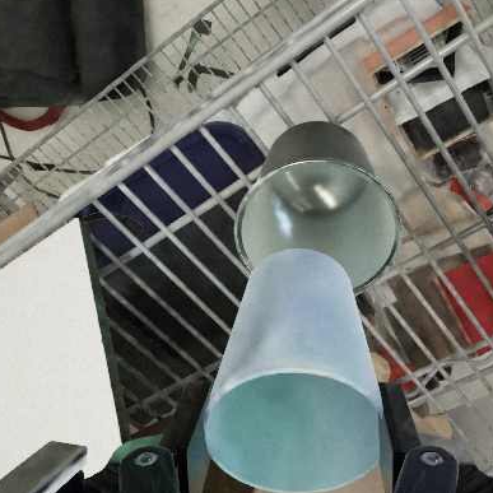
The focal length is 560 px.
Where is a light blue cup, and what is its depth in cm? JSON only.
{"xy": [320, 384], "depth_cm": 19.9}
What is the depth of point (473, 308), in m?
0.575
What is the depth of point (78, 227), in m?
0.314
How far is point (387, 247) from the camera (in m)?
0.257
